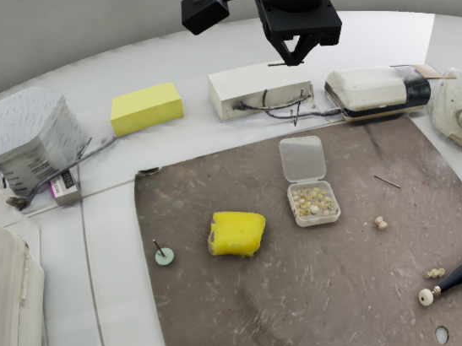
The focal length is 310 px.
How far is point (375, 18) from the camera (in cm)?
75.7
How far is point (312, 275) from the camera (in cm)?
34.8
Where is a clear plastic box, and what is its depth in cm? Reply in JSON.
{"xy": [304, 170], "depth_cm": 41.0}
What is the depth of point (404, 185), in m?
0.407
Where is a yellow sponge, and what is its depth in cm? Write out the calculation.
Position in the image: (232, 235)
Edges: (210, 232), (260, 236)
Apparent size = sqrt((260 - 210)^2 + (236 - 232)^2) = 50 px
True size: about 5.9 cm
Distance from the camera = focal length * true size / apparent size = 310 * 5.9 / 50 = 36.6 cm
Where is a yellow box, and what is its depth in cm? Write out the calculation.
Position in the image: (150, 101)
Edges: (110, 119), (180, 97)
Apparent size = sqrt((180 - 110)^2 + (119 - 97)^2) = 73 px
True size: about 11.9 cm
Distance from the camera = focal length * true size / apparent size = 310 * 11.9 / 73 = 50.5 cm
